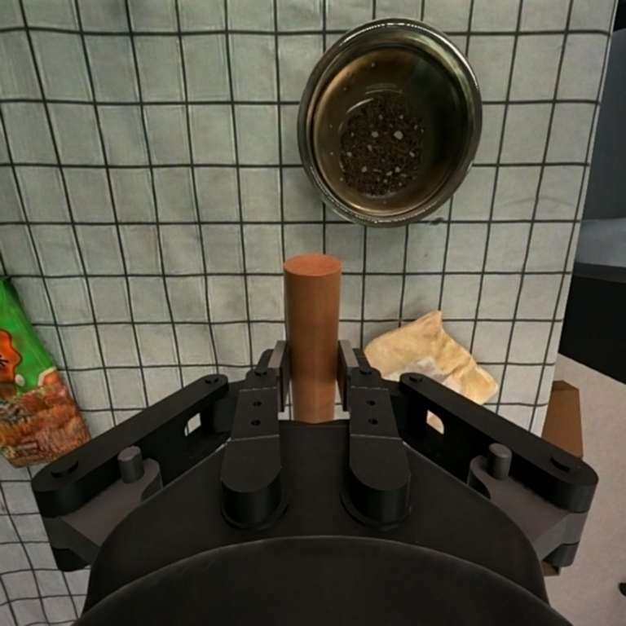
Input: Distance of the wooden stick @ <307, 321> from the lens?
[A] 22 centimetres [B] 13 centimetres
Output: B
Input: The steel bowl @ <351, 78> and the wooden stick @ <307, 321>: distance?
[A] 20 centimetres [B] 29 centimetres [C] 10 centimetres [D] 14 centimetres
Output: A
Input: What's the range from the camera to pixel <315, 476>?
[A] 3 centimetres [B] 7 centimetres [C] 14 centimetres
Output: B
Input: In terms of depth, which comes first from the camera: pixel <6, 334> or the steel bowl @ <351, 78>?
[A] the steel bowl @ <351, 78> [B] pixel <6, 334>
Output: A
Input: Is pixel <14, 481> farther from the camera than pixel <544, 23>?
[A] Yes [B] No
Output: A
